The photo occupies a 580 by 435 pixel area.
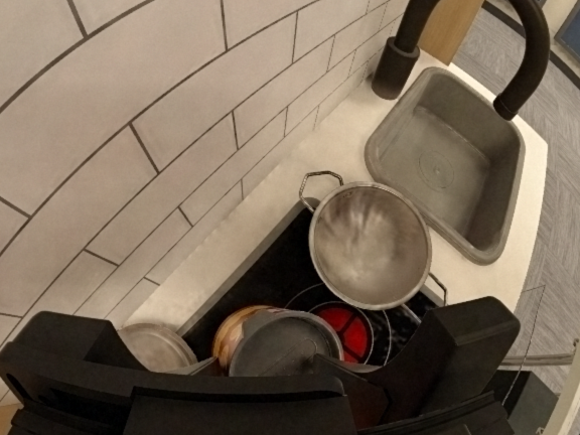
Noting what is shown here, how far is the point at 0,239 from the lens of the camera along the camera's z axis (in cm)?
6.2

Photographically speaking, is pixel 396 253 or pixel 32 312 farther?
pixel 396 253

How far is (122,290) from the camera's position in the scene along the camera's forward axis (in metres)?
0.160

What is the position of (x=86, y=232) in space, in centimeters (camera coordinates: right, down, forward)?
(-8.5, 0.7, 10.1)

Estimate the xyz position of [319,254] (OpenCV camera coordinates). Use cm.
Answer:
(2.2, 2.7, 21.2)

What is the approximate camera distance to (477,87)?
342mm

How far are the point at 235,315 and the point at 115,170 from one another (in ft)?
0.381

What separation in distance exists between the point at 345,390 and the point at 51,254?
4.92 inches

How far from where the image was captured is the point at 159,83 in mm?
88

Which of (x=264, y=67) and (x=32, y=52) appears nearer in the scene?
(x=32, y=52)

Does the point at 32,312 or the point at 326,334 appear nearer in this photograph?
the point at 32,312

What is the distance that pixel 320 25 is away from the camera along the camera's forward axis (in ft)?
0.492

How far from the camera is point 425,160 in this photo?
35.6 cm

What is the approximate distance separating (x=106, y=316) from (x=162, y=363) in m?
0.051

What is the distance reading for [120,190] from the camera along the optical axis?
4.19 inches

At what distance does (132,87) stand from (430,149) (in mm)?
380

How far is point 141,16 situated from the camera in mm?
62
